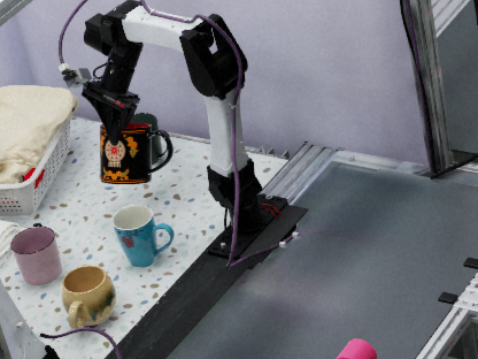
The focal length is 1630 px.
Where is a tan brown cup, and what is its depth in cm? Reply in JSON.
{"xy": [87, 282], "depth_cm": 311.0}
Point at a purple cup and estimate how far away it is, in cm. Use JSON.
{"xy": [38, 256], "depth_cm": 316.5}
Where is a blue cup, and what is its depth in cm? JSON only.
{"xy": [135, 244], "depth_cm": 314.7}
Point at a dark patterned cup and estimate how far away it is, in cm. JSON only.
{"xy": [126, 154], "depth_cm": 322.2}
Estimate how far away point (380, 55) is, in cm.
321.1
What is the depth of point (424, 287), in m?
2.954
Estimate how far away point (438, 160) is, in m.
3.231
